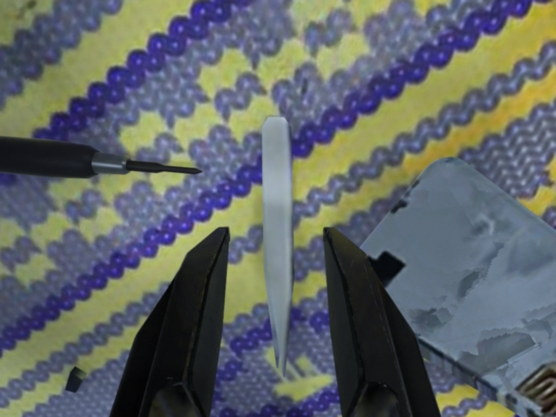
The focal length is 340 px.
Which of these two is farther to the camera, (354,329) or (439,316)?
(439,316)

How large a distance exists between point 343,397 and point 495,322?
109mm

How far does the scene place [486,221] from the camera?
139 mm

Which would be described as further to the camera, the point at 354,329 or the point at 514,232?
the point at 514,232

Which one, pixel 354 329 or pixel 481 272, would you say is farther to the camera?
pixel 481 272

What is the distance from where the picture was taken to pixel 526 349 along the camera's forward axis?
0.518 ft

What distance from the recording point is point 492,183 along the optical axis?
130 mm

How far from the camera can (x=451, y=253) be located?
0.470 ft

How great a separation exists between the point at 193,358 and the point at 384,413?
0.04 meters

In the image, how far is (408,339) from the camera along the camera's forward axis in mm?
78

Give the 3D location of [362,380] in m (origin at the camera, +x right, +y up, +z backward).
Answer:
(0.017, -0.034, -0.067)

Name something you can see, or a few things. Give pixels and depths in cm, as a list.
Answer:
- black screwdriver (15,151): 12.0 cm
- metal tweezers (278,180): 13.2 cm

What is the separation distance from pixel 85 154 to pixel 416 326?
6.02 inches

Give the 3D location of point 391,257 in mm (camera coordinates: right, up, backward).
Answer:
(48, -21, -144)

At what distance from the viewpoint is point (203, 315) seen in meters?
0.08

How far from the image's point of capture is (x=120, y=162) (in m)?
0.12

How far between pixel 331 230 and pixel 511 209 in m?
0.08

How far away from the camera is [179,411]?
0.244 ft
